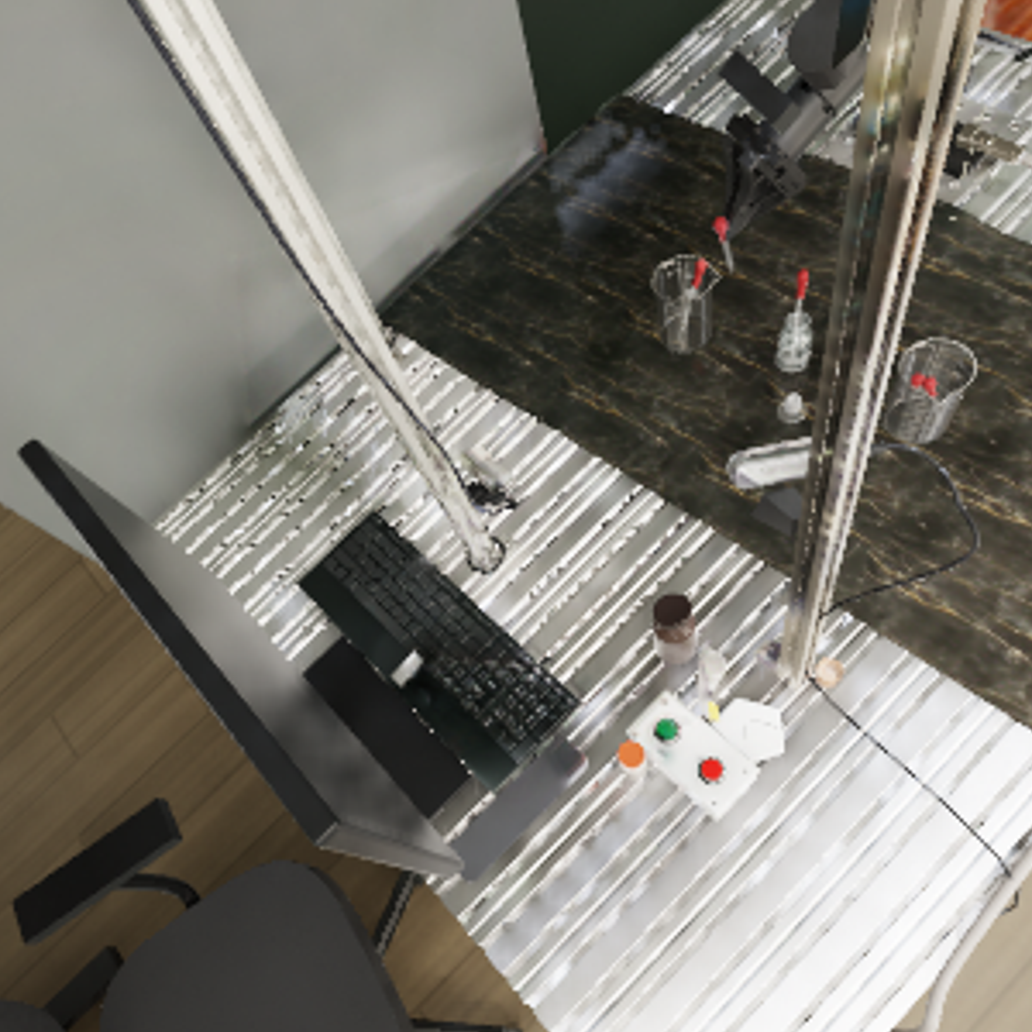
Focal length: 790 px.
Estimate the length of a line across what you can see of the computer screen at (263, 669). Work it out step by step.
Physical size: about 58.6 cm
Opposite edges: (80, 471), (455, 876)
Apparent size = sqrt((455 - 80)^2 + (876 - 471)^2) = 552 px
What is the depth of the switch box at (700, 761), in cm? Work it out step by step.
Physical size: about 13.5 cm
Opposite edges: (646, 712), (739, 796)
Apparent size = sqrt((739 - 646)^2 + (796 - 712)^2) = 125 px
Depth = focal length * physical size / apparent size = 790 * 13.5 / 125 = 85.3 cm
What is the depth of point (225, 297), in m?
1.178
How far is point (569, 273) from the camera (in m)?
1.281
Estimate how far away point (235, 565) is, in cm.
122.3
